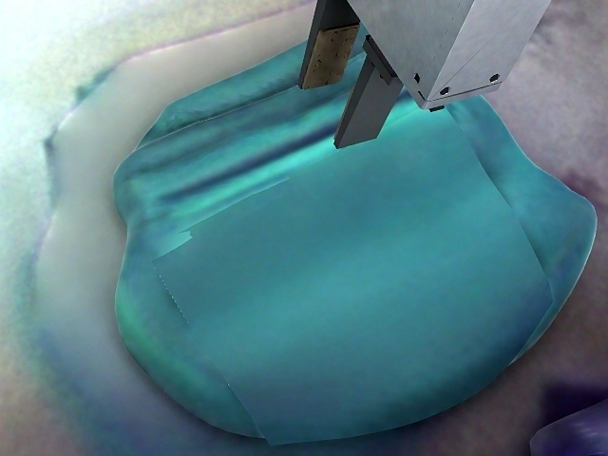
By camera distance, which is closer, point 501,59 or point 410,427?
point 501,59

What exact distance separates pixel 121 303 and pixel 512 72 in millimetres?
328

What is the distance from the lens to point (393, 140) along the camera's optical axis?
557 mm

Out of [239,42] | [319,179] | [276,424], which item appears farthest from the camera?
[239,42]

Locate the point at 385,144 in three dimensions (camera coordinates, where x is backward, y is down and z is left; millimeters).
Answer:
(-556, -52, -51)

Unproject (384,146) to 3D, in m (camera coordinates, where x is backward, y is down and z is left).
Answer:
(-0.556, -0.050, -0.050)

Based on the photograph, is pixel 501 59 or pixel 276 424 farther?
pixel 276 424

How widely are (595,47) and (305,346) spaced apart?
329 mm

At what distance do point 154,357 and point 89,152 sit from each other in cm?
16.9

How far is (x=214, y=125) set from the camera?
580 millimetres

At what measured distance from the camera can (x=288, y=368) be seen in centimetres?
50.8

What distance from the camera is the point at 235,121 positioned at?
582mm

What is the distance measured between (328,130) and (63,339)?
0.706 ft

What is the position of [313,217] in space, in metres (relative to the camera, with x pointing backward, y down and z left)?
(-0.539, -0.007, -0.006)

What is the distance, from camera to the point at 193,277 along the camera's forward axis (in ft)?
1.708

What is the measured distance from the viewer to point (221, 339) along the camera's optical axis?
1.678 ft

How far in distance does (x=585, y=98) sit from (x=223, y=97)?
262 millimetres

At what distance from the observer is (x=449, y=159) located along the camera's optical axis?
21.82 inches

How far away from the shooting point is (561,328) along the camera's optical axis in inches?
23.10

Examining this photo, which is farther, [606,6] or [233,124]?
[606,6]

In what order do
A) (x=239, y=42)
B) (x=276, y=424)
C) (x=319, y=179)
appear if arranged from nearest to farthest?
(x=276, y=424) < (x=319, y=179) < (x=239, y=42)

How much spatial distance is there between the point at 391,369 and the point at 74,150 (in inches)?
10.53

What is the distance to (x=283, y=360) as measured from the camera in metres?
0.508
